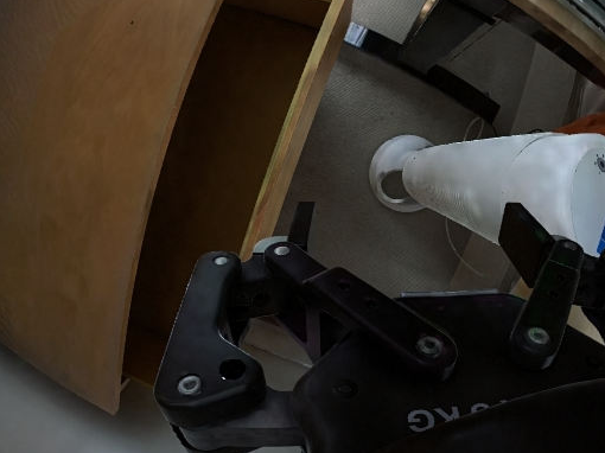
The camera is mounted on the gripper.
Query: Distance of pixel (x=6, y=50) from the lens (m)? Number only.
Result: 0.432
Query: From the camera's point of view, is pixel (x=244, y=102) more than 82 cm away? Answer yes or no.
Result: No.
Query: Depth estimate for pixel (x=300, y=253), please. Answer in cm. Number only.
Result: 11.0
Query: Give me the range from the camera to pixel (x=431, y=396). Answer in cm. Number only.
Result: 6.4
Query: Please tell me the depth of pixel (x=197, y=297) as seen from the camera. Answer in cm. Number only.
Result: 9.3
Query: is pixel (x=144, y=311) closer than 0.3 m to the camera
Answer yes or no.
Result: No.
